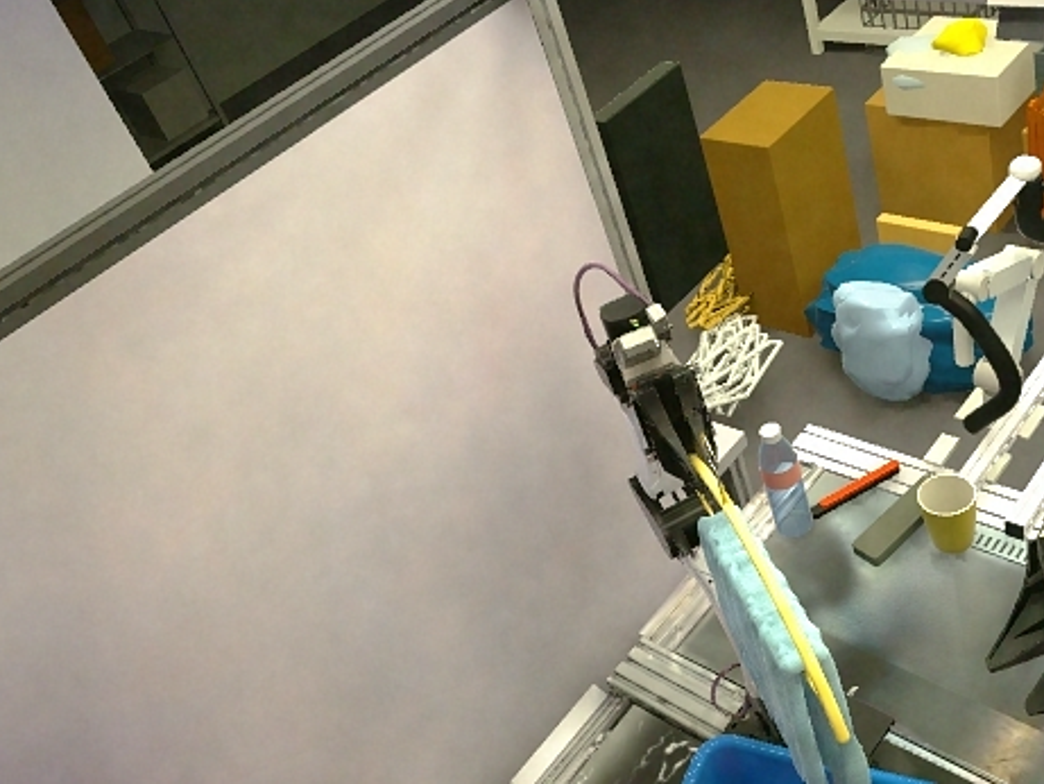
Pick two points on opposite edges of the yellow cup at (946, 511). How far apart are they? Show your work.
Actual size: about 11.5 cm
Opposite edges: (946, 474), (946, 552)
Size in pixels = 552 - 474 = 78 px
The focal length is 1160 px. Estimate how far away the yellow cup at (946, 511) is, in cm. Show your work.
Depth = focal length * actual size / size in pixels = 1160 * 11.5 / 78 = 171.0 cm
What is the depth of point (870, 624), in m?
1.67
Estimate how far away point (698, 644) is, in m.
1.72
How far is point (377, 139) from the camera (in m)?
1.22
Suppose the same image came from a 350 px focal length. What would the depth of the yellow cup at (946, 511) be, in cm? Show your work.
Depth = focal length * actual size / size in pixels = 350 * 11.5 / 78 = 51.6 cm
